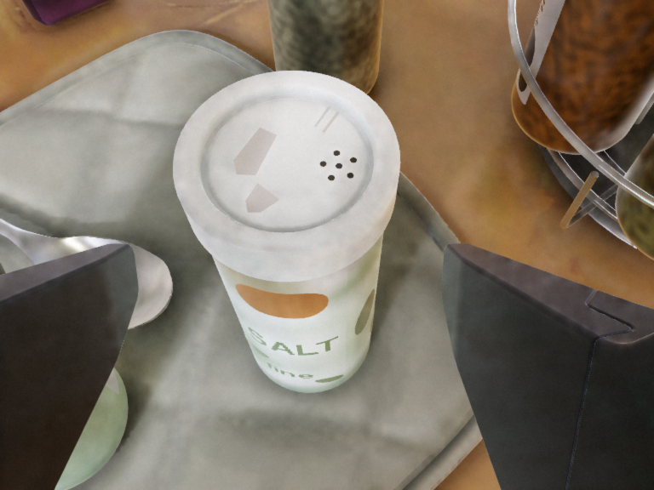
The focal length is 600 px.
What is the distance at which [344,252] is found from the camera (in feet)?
0.337

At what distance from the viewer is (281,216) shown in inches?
4.05

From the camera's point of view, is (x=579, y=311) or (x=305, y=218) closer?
(x=579, y=311)

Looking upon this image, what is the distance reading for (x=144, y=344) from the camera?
0.190m

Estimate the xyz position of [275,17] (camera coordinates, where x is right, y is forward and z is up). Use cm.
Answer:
(-1.8, 20.9, 7.9)

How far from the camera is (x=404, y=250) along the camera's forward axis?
0.205 meters

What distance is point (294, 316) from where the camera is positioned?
125 mm

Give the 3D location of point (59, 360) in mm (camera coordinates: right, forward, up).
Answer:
(-37, 83, -16)

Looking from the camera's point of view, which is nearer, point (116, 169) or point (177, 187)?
point (177, 187)

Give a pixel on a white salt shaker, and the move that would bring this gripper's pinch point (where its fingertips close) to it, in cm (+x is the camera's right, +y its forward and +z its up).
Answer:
(307, 190), offset (0.4, -0.6, 1.5)

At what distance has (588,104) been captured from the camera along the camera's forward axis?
0.183m

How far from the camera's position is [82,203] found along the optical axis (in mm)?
217

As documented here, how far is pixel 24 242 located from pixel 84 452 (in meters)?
0.079

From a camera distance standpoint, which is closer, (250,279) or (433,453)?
(250,279)

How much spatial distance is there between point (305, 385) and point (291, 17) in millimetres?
121

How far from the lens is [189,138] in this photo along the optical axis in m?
0.109

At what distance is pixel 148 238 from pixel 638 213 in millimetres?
158

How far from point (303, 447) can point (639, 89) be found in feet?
0.474
